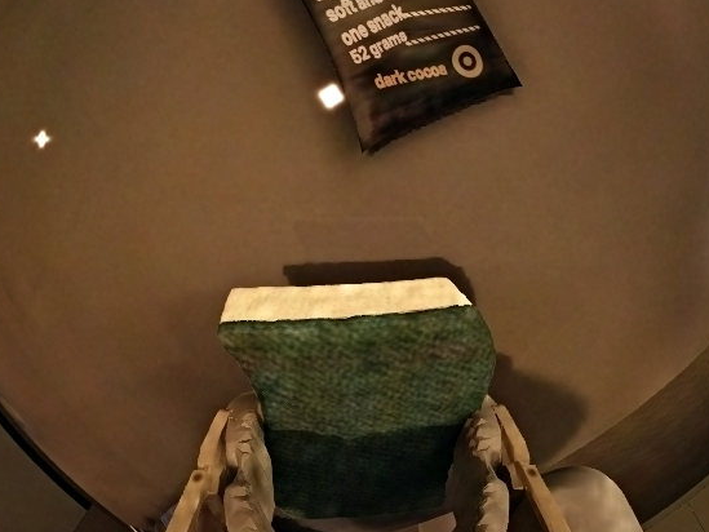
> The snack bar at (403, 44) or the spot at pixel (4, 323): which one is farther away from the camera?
the spot at pixel (4, 323)
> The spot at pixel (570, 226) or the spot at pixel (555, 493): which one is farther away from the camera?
the spot at pixel (555, 493)
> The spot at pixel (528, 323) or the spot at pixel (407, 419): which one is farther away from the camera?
the spot at pixel (528, 323)
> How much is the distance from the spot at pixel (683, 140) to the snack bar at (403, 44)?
157 millimetres
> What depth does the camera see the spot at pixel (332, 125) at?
133 millimetres
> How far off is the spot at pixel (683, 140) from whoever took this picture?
117 millimetres
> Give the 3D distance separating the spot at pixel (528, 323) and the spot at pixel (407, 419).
91 millimetres
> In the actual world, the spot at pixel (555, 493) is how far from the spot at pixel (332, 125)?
480 millimetres
